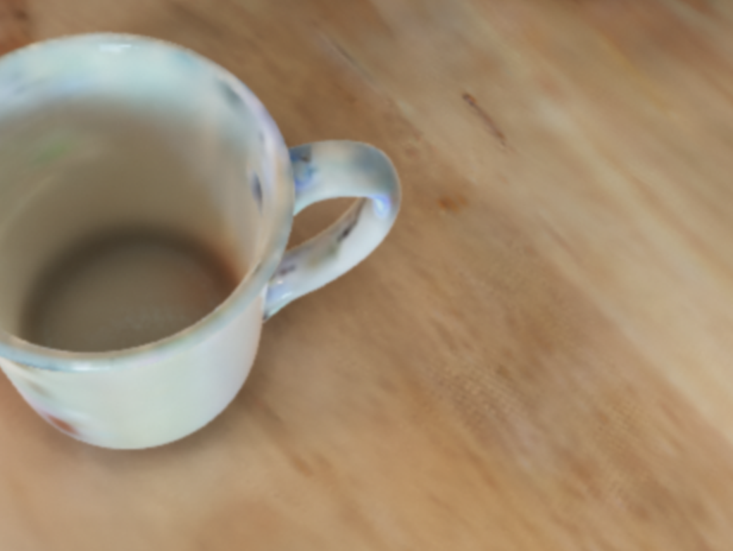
[request] Estimate how far from the lens the mug at (x=111, y=330) is.
[reply] 0.276 metres
[request] What is the Euclidean distance between the surface at (x=257, y=49) and the surface at (x=373, y=265)?
[reply] 0.093 metres
[request] Could you tell me how far apart the surface at (x=466, y=510) and the mug at (x=111, y=330) really are?
[reply] 0.118 metres
[request] How distant is the surface at (x=730, y=429) from the surface at (x=451, y=337)?
[reply] 0.095 metres
